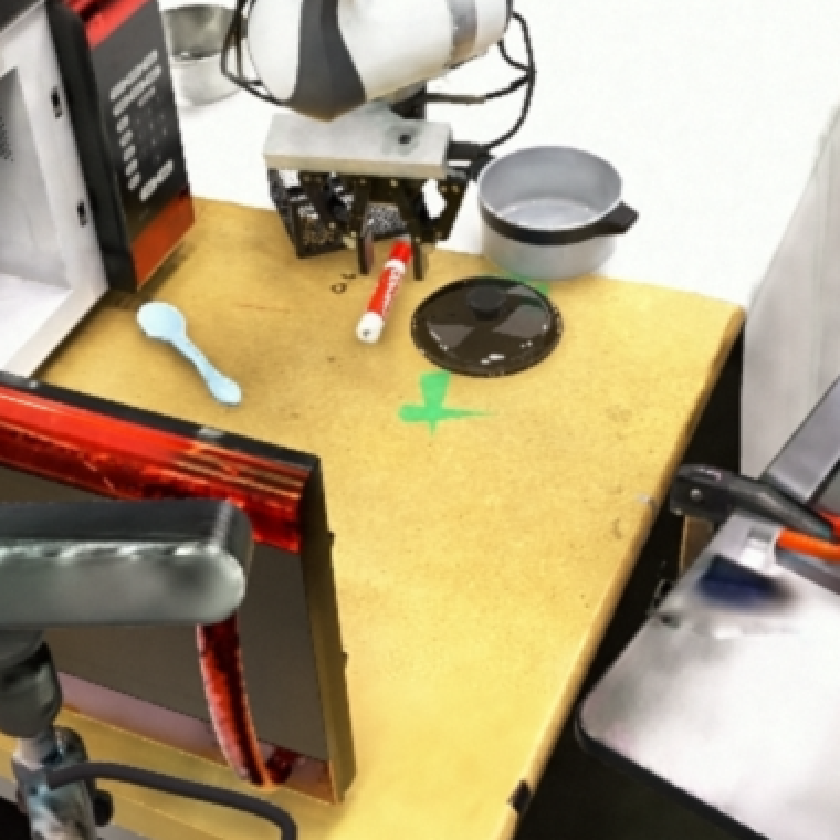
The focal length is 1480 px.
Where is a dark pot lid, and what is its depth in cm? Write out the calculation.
Position in the image: (471, 345)
Edge pixels: (411, 327), (563, 327)
Size in pixels = 563 - 411 = 152 px
True size ≈ 12.3 cm
Depth = focal length * true size / size in pixels = 1480 * 12.3 / 152 = 119.8 cm
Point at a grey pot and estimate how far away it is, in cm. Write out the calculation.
Position in the image: (531, 204)
Edge pixels: (479, 224), (622, 200)
Size in pixels = sqrt((622 - 479)^2 + (224 - 200)^2) = 145 px
True size ≈ 12.0 cm
Depth = focal length * true size / size in pixels = 1480 * 12.0 / 145 = 122.5 cm
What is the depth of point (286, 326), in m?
1.224
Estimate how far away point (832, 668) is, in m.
0.801
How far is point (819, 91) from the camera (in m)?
1.445
